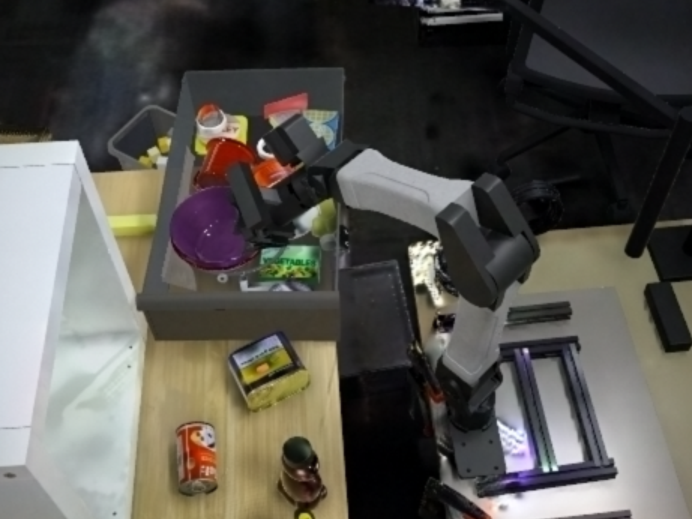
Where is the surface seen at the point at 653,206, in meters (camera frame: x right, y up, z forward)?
(0.494, 0.086, 1.379)

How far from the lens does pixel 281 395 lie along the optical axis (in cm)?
126.7

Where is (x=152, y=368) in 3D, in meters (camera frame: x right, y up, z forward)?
(-0.295, -0.166, 1.309)

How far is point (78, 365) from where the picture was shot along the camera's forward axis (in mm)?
1268

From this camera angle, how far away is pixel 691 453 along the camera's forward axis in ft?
4.19

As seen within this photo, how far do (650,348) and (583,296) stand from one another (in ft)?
0.44

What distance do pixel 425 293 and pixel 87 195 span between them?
2.045 feet

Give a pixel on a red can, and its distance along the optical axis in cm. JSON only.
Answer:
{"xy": [192, 467], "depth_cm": 116.1}

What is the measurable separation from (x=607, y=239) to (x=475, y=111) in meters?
1.41

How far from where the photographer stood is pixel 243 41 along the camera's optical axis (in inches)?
121.14

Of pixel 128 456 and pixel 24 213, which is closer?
pixel 24 213

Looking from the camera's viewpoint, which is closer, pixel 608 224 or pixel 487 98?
pixel 608 224

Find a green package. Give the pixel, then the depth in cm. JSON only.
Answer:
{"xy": [308, 257], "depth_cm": 139.8}

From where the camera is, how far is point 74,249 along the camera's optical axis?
3.705ft

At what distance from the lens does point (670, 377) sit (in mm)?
1351

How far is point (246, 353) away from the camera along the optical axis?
1.26m

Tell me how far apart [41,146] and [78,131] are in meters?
1.90

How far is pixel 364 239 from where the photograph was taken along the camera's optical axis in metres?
2.54

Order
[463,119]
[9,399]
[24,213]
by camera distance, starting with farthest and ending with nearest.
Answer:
1. [463,119]
2. [24,213]
3. [9,399]
